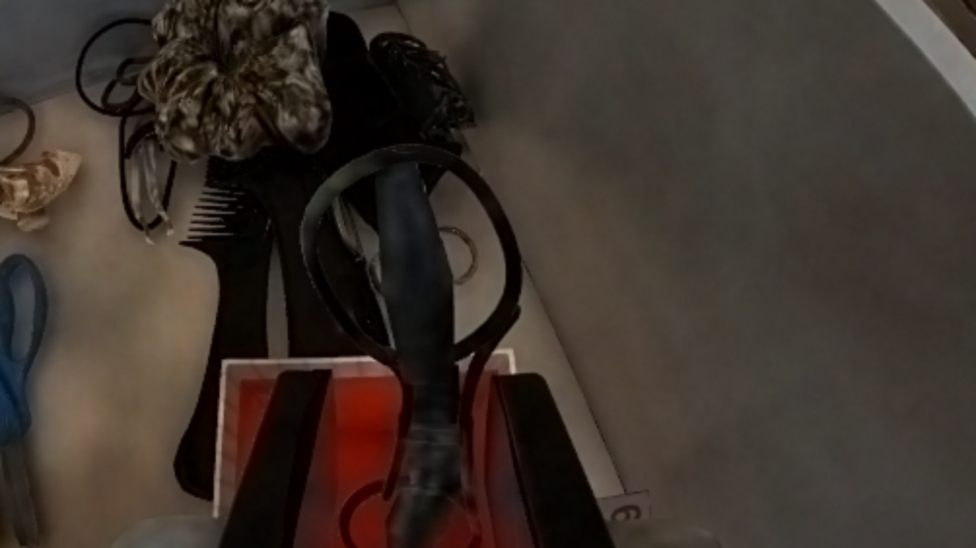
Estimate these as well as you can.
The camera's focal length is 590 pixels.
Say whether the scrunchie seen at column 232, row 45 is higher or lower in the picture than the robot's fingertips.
higher
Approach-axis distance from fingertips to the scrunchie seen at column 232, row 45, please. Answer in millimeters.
approximately 196 mm
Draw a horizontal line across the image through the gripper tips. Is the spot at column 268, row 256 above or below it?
above
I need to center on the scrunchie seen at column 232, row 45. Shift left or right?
left
